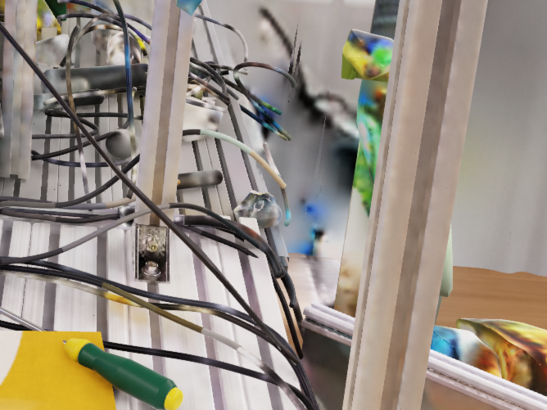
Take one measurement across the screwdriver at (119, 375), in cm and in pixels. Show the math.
Physical size: about 2.1 cm
Edge pixels: (114, 386), (128, 358)
Apparent size = sqrt((128 - 114)^2 + (386 - 358)^2) = 31 px
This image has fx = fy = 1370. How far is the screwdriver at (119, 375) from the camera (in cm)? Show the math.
Distance from the camera = focal length * physical size / apparent size = 1370 * 2.1 / 31 = 92.8 cm
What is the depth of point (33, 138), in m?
1.439
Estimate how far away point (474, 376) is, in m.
1.073
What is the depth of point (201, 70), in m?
1.616
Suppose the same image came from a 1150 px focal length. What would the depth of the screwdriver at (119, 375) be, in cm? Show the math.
Distance from the camera = focal length * physical size / apparent size = 1150 * 2.1 / 31 = 77.9 cm
